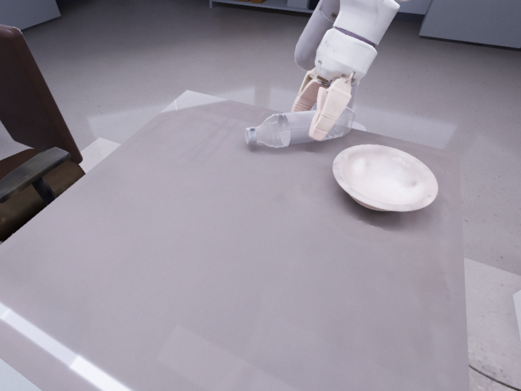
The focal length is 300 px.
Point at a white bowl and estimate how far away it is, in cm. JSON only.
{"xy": [359, 177], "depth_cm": 51.4}
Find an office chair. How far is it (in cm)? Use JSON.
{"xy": [17, 91], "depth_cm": 107.7}
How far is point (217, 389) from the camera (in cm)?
30.8
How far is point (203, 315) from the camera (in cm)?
36.1
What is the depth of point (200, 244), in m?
0.432
